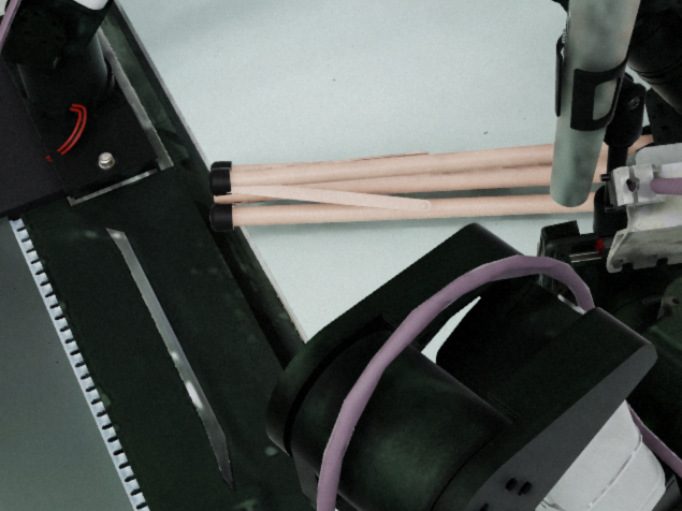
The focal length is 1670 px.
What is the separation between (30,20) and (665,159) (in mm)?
490

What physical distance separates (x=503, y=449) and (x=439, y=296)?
59mm

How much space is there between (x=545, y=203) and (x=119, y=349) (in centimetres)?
31.1

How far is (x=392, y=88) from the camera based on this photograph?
1274 millimetres

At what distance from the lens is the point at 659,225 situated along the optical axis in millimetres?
875

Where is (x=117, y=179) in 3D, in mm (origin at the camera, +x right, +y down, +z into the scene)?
(-163, -55, 1222)

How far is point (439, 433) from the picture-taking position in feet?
1.97

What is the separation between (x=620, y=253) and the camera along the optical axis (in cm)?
90.2

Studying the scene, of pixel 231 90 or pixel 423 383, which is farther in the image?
pixel 231 90

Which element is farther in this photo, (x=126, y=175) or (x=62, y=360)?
(x=126, y=175)

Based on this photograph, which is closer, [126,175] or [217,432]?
[217,432]

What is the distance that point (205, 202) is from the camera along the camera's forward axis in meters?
1.23

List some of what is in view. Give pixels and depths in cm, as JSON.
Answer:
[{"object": "black microphone stand", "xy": [623, 130], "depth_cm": 94.4}, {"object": "silver microphone", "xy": [613, 3], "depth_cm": 83.8}]

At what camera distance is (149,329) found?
1147 mm

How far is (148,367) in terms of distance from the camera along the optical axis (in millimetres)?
1127

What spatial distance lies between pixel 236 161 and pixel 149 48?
142 millimetres

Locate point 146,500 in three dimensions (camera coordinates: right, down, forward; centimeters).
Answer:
(-12.3, 15.6, 106.5)

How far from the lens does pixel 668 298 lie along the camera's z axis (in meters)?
0.83
